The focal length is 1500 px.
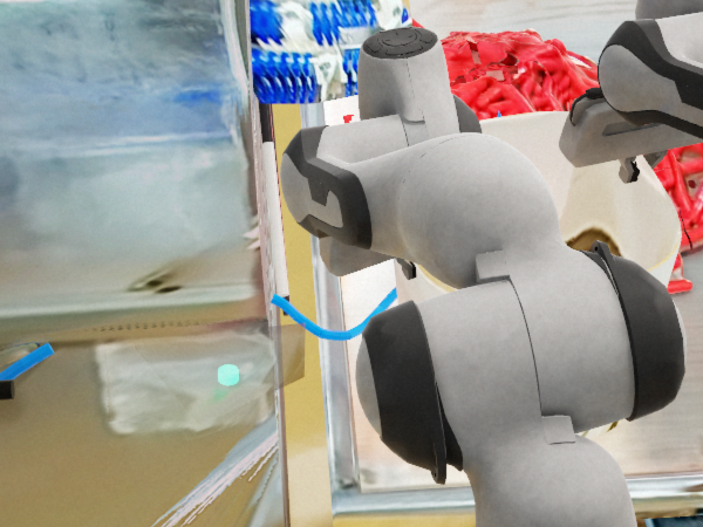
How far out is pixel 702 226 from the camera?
6.450 ft

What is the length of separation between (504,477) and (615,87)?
23.12 inches

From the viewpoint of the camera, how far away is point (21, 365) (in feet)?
5.417

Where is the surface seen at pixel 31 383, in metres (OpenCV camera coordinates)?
(-0.369, 0.138, 1.725)

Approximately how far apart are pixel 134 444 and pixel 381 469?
0.316 m

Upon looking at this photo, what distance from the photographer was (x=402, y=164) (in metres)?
1.120

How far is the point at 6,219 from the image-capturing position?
145.6 centimetres

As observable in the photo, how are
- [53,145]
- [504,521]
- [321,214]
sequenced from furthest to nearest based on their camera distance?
[53,145] → [321,214] → [504,521]

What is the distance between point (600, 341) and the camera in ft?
3.119

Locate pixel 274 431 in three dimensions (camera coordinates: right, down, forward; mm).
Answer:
(-93, 204, 1822)

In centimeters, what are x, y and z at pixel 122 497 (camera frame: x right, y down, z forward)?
(-29.0, 29.6, 189.9)

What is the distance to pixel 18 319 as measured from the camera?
1577mm

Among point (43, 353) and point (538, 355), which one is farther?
point (43, 353)

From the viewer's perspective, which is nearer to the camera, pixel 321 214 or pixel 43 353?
pixel 321 214

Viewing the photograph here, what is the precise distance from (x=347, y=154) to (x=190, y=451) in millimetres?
653

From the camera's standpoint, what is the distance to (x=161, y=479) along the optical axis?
187.7 centimetres

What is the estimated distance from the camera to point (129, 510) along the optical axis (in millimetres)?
1920

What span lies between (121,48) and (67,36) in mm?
53

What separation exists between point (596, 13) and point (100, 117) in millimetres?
1098

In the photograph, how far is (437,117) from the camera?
1324 mm

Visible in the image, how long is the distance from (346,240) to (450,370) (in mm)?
268

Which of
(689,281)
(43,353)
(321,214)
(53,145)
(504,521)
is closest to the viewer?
(504,521)

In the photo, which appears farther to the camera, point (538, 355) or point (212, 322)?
point (212, 322)
